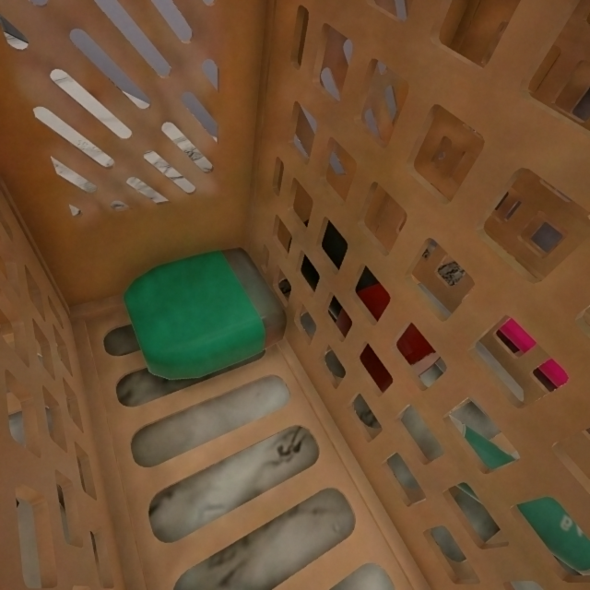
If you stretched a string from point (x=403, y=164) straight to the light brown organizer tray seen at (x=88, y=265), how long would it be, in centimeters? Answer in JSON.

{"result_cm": 12.1}

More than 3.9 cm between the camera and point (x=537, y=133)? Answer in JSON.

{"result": true}

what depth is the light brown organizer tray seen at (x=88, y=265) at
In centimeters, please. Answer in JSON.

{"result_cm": 13.8}

